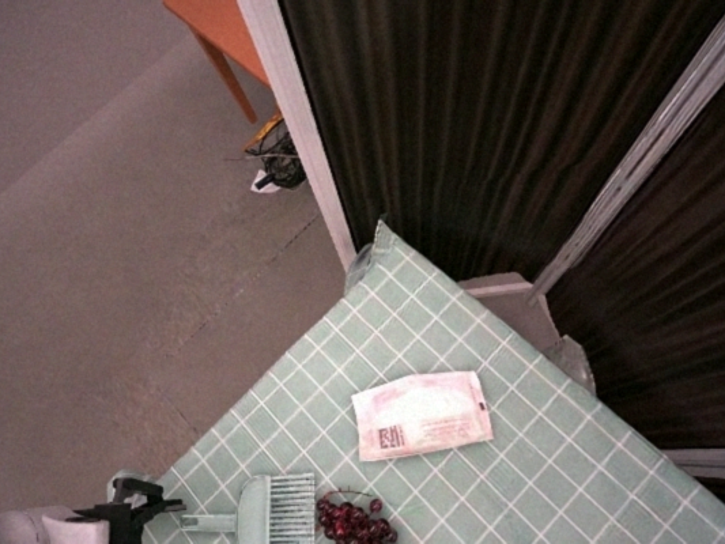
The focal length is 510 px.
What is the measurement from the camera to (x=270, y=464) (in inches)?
28.34

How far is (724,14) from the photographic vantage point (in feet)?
1.716

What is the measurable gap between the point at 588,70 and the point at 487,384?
41.6cm

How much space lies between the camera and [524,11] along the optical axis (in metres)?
0.490

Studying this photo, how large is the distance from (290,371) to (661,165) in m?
0.602

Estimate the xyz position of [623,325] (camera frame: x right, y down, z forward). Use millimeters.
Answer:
(479, 99, 963)

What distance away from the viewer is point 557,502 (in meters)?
0.668

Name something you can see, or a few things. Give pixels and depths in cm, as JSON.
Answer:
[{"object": "light green utensil", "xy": [252, 525], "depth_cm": 69.1}]

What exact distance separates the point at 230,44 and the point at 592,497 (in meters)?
1.240

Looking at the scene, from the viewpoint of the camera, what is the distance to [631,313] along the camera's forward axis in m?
0.922

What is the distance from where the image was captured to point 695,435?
89.3cm

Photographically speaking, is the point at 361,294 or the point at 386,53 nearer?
the point at 386,53

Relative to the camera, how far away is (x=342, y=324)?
77.8 centimetres

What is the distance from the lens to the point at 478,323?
0.757 metres

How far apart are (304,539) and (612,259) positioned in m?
0.693

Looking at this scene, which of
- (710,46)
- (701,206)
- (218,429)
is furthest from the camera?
(218,429)

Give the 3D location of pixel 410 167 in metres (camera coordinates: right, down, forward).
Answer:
(0.068, -0.149, 0.737)

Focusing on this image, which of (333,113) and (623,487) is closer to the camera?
(333,113)
